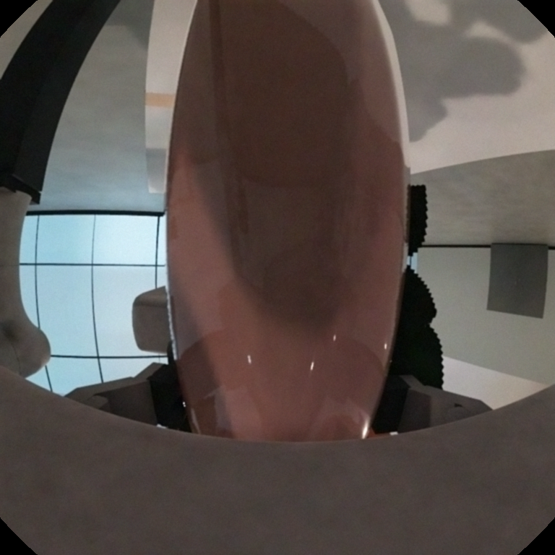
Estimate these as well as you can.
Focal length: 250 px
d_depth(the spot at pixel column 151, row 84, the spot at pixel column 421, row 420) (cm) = 10
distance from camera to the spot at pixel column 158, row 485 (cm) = 2
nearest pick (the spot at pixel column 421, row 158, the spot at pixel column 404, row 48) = spot at pixel column 404, row 48
